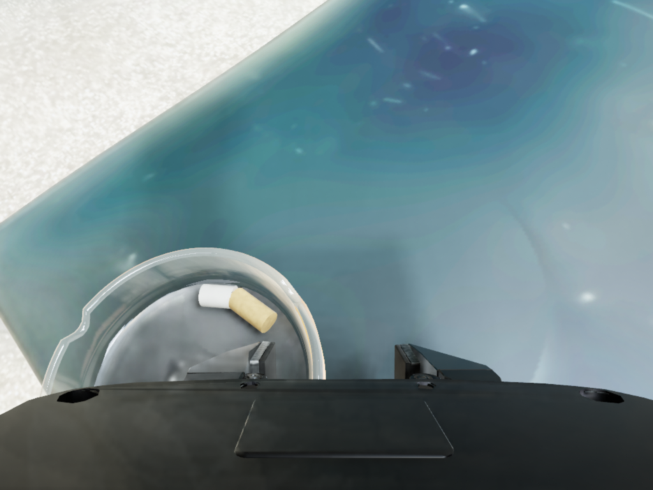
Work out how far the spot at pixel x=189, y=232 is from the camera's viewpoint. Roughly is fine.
22 cm.
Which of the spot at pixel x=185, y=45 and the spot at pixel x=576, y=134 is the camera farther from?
The spot at pixel x=185, y=45.
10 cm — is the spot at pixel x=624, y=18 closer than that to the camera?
No.
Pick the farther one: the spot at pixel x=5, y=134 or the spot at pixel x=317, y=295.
The spot at pixel x=5, y=134.
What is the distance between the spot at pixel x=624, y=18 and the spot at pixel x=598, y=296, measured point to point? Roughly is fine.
19 cm.
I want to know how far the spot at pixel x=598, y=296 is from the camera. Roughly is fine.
18 cm.
